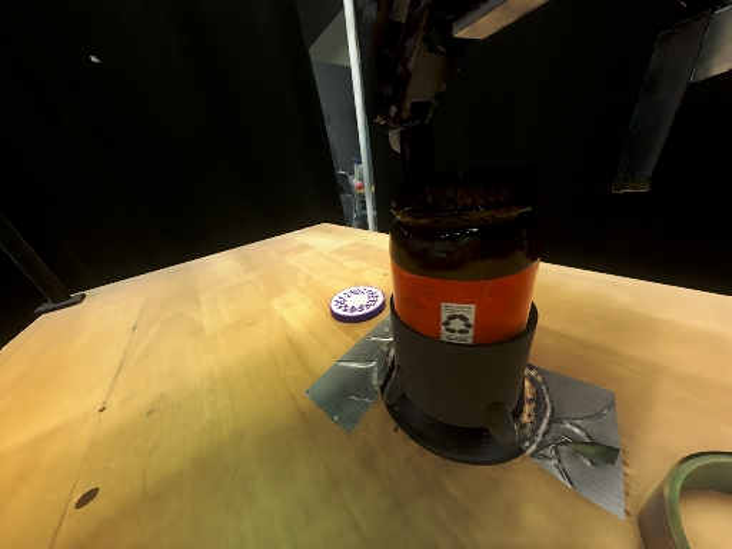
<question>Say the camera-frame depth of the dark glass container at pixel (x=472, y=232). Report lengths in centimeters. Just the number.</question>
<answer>8.1</answer>
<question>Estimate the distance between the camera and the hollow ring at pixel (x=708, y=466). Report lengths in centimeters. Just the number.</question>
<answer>8.5</answer>
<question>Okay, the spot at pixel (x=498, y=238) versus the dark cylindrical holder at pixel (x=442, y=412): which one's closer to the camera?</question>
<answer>spot at pixel (x=498, y=238)</answer>
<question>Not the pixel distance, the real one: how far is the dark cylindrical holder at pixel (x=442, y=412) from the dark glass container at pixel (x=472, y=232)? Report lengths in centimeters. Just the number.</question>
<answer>10.1</answer>
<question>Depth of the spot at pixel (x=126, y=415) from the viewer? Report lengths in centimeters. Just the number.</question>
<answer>16.8</answer>
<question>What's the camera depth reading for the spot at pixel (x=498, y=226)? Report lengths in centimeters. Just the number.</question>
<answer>8.0</answer>
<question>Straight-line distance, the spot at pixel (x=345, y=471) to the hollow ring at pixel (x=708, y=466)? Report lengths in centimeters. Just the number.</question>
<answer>15.2</answer>
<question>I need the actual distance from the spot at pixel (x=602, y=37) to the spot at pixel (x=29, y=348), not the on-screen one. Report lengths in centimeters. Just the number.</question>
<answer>88.4</answer>
